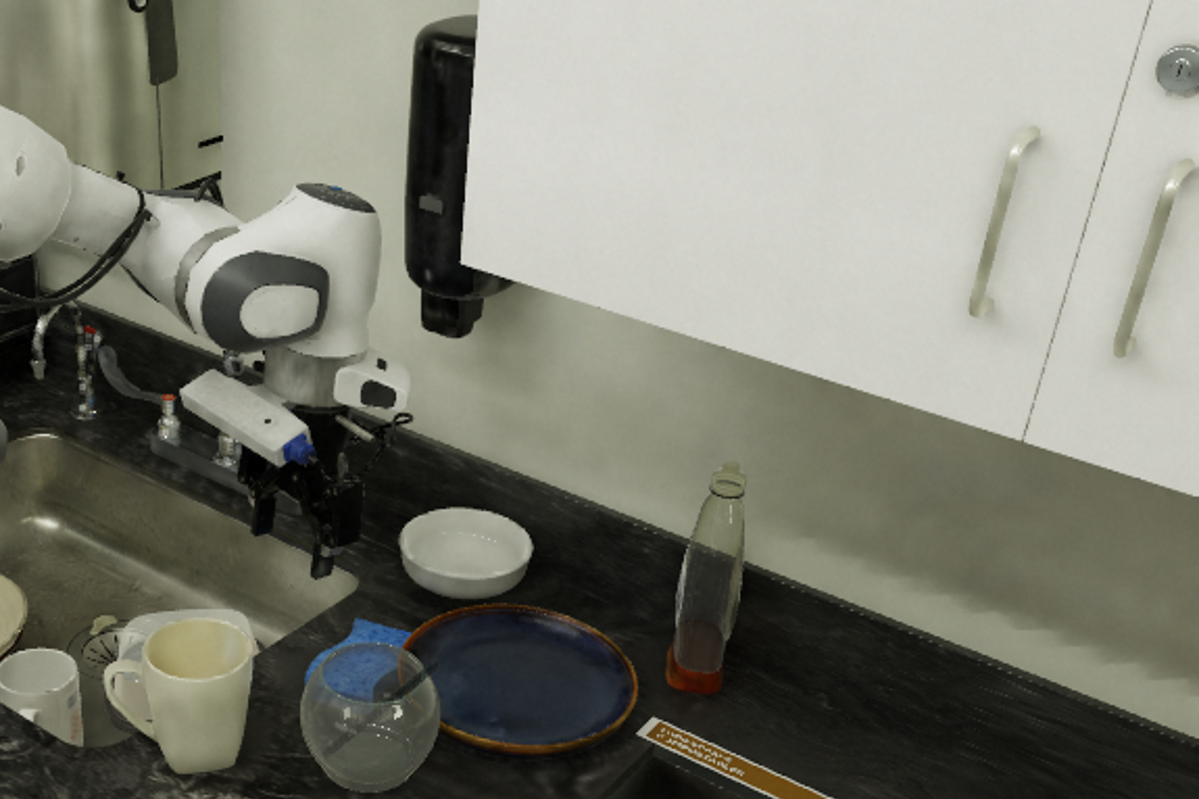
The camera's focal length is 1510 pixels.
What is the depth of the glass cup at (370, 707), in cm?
131.7
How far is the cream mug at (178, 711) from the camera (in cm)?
129.4
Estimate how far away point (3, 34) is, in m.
1.51
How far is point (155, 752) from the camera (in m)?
1.32
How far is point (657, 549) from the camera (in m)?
1.49
